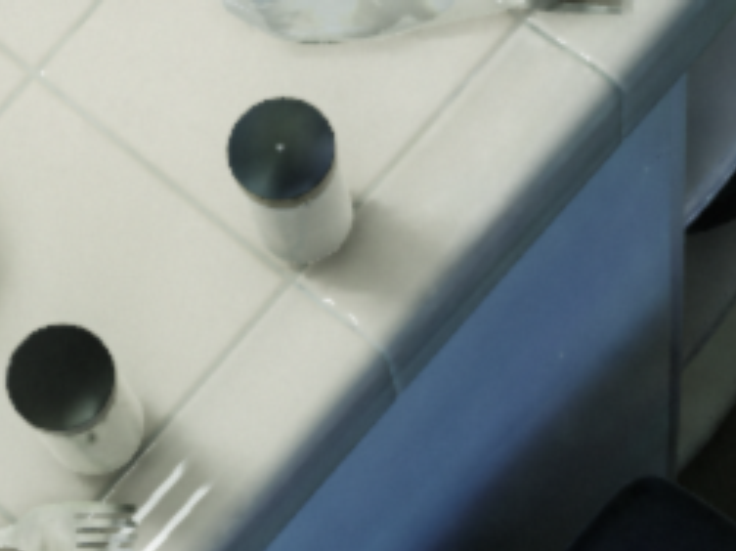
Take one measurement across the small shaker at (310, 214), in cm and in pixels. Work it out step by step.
Real span ≈ 4.3 cm
Edges: (255, 233), (351, 201)
Span in pixels = sqrt((351 - 255)^2 + (233 - 201)^2) = 101 px
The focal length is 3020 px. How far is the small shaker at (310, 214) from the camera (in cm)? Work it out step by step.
Distance = focal length * real span / span in pixels = 3020 * 4.3 / 101 = 128.6 cm
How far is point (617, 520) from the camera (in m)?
1.555
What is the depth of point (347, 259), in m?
1.294
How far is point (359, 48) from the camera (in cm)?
131.7
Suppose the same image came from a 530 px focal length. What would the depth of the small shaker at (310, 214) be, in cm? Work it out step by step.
Distance = focal length * real span / span in pixels = 530 * 4.3 / 101 = 22.6 cm
